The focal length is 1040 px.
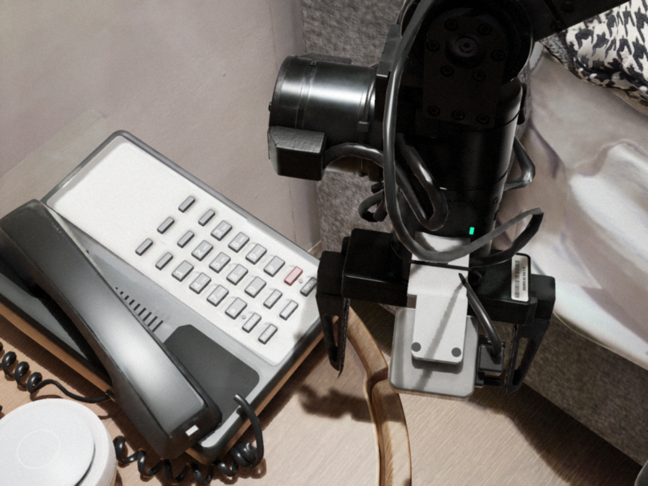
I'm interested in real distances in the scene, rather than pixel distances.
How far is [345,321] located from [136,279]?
156mm

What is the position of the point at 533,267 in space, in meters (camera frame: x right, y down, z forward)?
(0.205, 0.024, 1.018)

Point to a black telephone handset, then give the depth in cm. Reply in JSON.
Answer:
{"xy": [35, 247], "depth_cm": 66.7}

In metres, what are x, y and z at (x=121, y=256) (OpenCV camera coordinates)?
(-0.136, 0.009, 0.701)

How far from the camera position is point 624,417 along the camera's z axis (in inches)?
43.88

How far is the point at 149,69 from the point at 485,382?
55.9 centimetres

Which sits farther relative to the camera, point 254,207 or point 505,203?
point 254,207

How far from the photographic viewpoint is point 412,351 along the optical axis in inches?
19.99

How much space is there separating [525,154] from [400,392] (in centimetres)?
16.0

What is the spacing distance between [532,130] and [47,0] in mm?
424

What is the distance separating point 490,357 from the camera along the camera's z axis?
0.51 meters

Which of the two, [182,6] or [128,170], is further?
[182,6]

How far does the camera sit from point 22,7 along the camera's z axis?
813 mm

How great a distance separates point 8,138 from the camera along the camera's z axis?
0.88 m

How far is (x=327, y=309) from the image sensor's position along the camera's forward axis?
61.2cm

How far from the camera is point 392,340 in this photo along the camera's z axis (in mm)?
1398

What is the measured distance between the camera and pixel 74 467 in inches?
23.59

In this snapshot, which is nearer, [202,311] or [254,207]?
[202,311]
